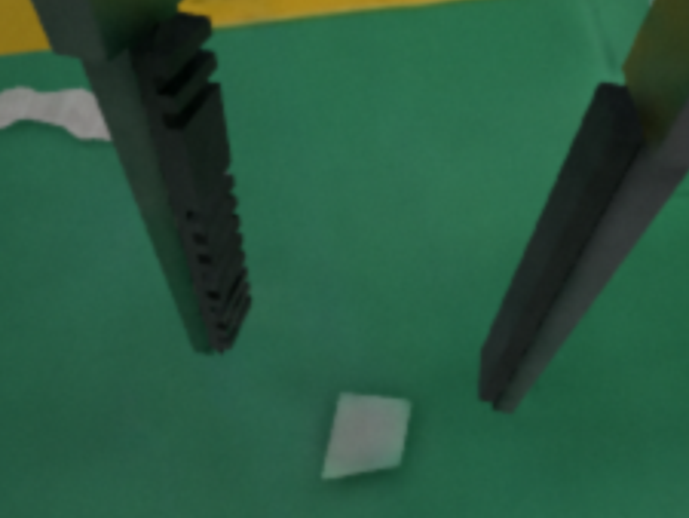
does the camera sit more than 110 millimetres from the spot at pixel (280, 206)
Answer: yes
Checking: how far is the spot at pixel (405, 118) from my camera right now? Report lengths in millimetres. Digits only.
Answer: 229
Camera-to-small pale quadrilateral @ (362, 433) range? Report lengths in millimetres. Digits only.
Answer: 149
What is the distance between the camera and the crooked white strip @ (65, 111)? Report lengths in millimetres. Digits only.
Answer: 225
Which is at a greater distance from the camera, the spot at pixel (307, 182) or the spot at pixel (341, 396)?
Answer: spot at pixel (307, 182)
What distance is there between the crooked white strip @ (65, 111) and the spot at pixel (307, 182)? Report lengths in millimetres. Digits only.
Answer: 106
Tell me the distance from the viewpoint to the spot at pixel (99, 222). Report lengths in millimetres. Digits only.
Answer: 198
